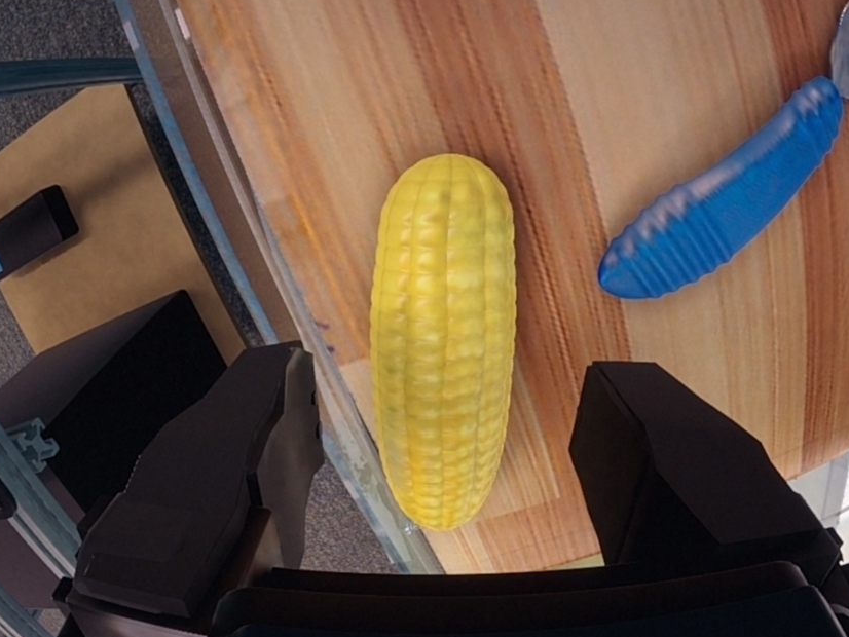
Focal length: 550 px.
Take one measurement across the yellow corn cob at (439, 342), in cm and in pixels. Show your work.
Real size ≈ 3.1 cm
Edge pixels: (371, 342), (513, 342)
Size in pixels = 513 - 371 = 142 px
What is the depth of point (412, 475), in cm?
11.9
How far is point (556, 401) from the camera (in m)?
0.15
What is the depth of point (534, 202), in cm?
12.5
